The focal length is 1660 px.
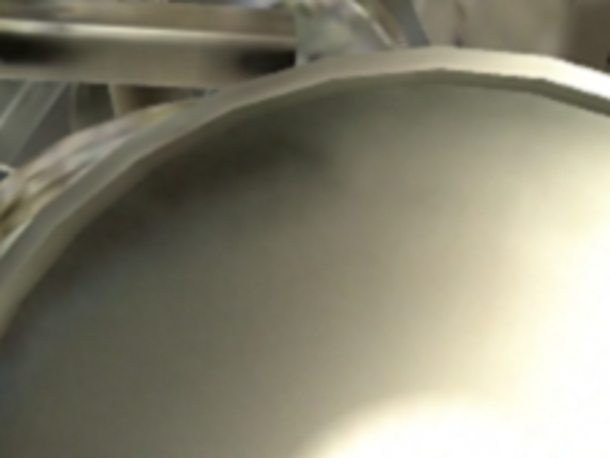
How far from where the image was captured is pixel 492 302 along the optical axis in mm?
103

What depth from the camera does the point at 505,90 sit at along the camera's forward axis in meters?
0.103

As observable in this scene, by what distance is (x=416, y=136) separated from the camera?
0.104 meters

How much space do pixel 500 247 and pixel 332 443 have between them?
0.016 m

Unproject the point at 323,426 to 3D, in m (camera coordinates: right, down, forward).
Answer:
(0.001, 0.012, 0.104)

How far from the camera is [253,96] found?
0.314 ft

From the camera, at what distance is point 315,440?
0.104m

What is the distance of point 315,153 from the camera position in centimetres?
10.4

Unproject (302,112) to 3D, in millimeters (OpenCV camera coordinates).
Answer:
(0, -7, 104)

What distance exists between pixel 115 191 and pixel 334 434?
0.020 metres

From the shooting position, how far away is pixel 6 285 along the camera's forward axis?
0.316ft

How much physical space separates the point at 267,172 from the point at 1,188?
12.9 cm

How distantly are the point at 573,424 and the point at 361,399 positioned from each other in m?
0.013

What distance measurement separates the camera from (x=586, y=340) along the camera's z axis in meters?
0.103

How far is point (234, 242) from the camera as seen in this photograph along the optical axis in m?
0.104

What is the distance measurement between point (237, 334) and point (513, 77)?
2.4 centimetres

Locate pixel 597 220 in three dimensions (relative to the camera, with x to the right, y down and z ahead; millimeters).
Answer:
(18, -1, 103)
